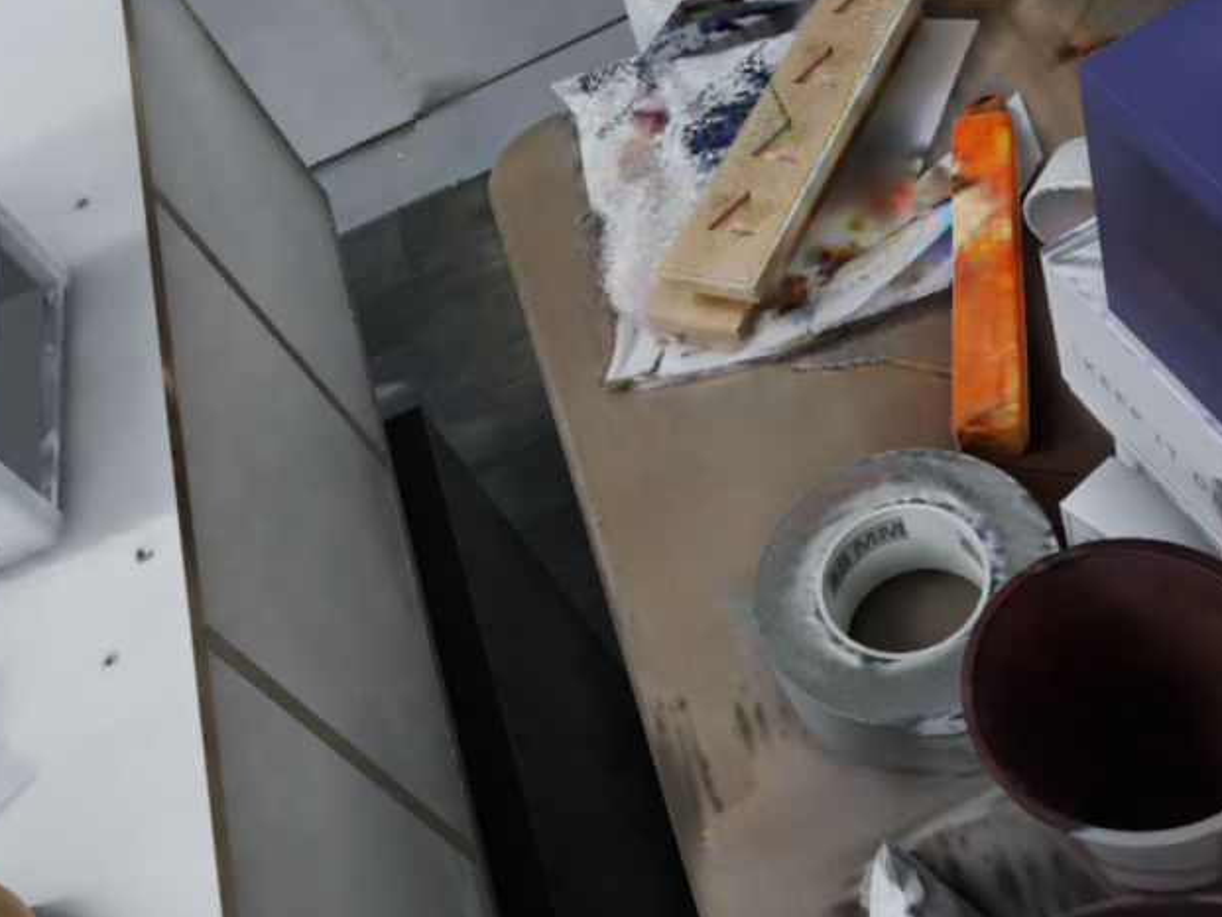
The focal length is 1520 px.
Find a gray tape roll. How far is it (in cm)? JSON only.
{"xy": [896, 715], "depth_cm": 52.9}
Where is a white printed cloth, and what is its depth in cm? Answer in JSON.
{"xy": [701, 107], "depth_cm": 80.4}
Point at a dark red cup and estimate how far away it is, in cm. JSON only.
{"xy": [1120, 711], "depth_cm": 50.7}
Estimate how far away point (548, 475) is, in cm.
169.7
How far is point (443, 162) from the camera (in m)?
2.032
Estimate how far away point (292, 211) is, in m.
1.124
